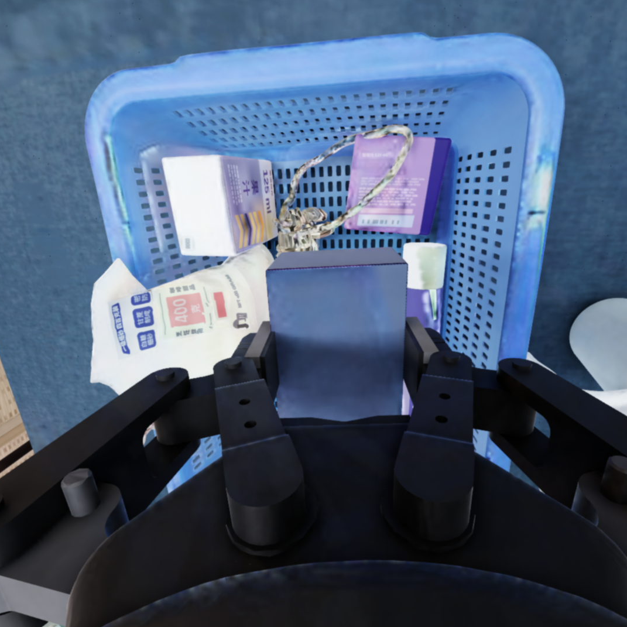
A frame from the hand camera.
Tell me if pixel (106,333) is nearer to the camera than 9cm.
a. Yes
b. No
b
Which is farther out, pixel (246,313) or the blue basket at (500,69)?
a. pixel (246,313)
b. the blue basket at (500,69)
a
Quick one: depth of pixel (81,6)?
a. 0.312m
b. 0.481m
a
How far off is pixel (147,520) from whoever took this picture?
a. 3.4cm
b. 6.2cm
b
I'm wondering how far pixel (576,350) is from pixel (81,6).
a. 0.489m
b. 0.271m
a
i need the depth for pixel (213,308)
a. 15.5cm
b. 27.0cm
b
